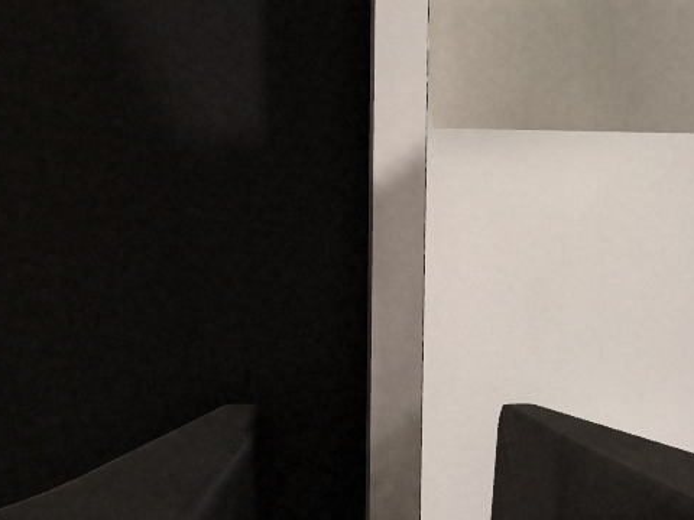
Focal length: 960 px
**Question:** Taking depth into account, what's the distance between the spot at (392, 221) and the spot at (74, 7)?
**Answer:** approx. 4.0cm

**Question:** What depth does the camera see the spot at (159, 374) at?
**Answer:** approx. 8.4cm

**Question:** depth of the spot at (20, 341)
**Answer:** approx. 8.9cm

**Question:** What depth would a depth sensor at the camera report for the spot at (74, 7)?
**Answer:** approx. 8.3cm

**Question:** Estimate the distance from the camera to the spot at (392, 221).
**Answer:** approx. 6.2cm

